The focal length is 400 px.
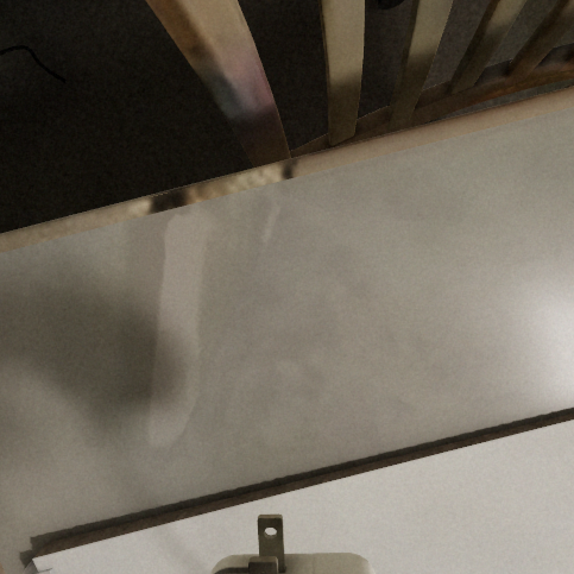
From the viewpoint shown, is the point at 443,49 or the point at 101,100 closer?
the point at 443,49

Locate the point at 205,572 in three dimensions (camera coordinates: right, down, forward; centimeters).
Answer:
(-4.4, 15.5, 22.1)

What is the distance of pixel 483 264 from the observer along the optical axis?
0.621ft

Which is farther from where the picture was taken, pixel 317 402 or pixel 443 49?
pixel 443 49

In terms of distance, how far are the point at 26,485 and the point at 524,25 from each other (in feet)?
3.659

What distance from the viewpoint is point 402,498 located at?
20.6 centimetres

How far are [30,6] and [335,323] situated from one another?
110.8 cm

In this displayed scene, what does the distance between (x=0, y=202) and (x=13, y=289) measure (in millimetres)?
965

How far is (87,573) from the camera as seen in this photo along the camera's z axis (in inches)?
8.84

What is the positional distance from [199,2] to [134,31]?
0.888 m

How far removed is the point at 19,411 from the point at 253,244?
154 mm

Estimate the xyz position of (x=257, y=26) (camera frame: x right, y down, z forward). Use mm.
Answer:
(-61, -566, 875)

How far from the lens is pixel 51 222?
20.4 centimetres

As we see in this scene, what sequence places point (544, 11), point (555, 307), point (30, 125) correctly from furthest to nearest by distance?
point (30, 125)
point (544, 11)
point (555, 307)

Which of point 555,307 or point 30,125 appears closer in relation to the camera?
point 555,307

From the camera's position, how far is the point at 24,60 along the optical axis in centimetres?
92.9

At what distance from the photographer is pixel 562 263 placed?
18.6cm

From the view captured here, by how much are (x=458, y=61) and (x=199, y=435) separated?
956 mm

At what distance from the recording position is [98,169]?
958 millimetres

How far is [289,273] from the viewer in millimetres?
198

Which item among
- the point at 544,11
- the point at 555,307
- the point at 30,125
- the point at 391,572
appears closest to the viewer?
the point at 555,307

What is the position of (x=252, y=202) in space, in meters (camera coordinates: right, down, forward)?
(-0.016, -0.040, 0.193)

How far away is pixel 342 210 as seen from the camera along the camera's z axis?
19.0 centimetres
